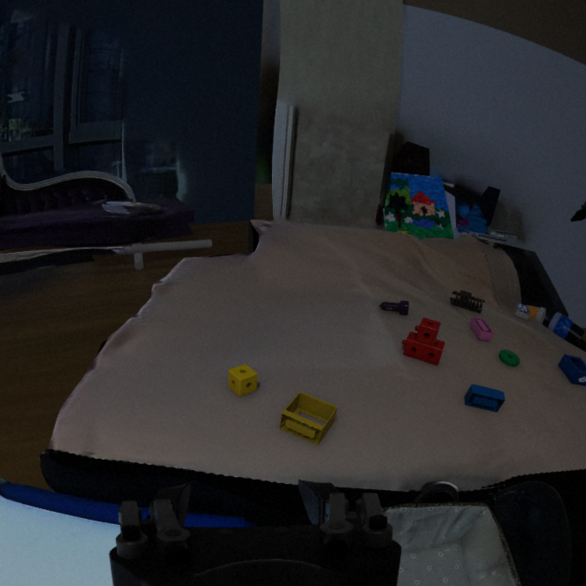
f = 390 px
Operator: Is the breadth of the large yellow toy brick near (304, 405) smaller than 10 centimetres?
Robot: Yes
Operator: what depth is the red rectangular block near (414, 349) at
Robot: 68.1 centimetres
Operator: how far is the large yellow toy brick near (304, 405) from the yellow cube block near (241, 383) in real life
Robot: 10.5 centimetres
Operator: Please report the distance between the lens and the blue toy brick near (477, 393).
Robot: 56.0 centimetres
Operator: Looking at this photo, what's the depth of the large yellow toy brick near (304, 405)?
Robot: 59.8 centimetres
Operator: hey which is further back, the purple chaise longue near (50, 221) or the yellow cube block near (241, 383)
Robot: The purple chaise longue
